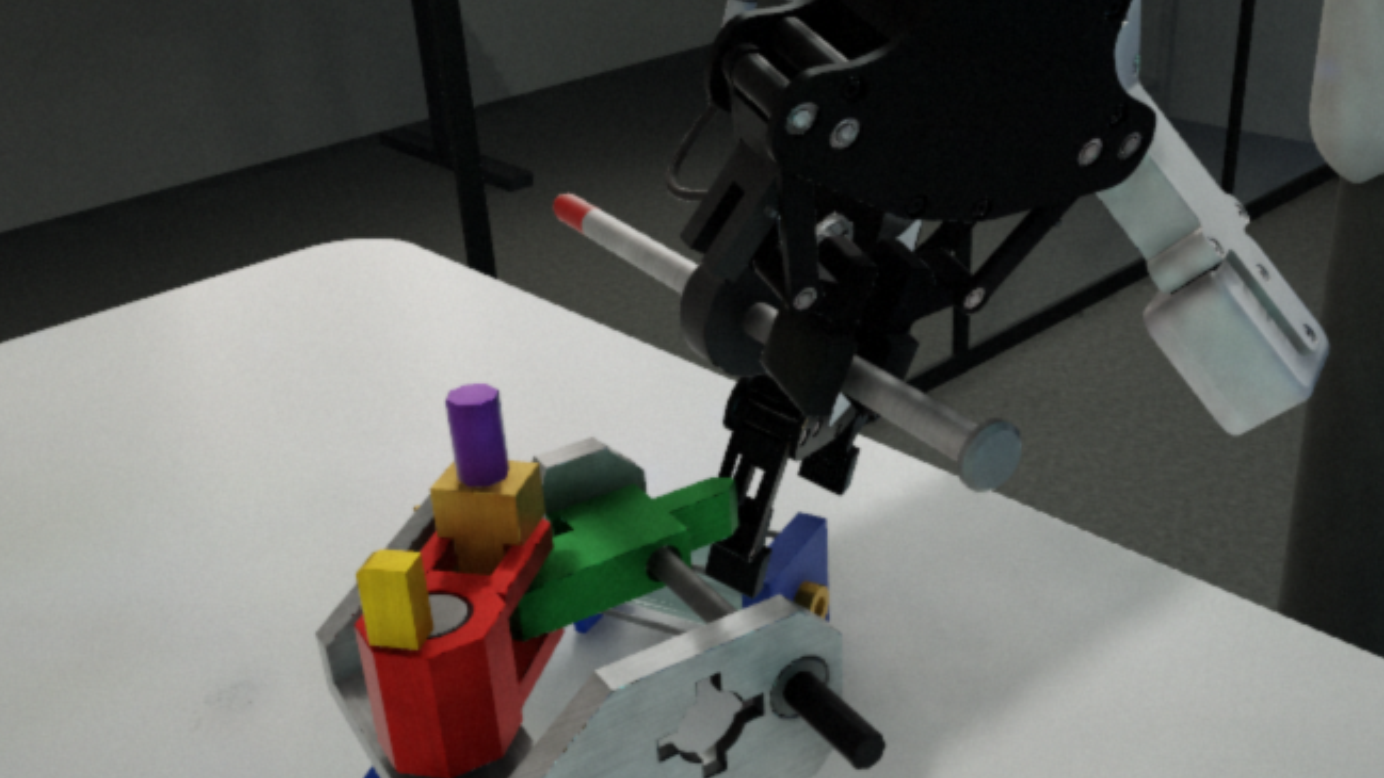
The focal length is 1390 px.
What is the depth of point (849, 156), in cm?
23.9
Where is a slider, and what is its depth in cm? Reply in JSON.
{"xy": [512, 508], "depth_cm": 35.7}
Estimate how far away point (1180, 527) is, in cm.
189.6
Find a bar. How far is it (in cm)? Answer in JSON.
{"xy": [811, 695], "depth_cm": 32.7}
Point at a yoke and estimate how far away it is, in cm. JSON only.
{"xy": [470, 700], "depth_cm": 33.2}
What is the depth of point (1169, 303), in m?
0.361
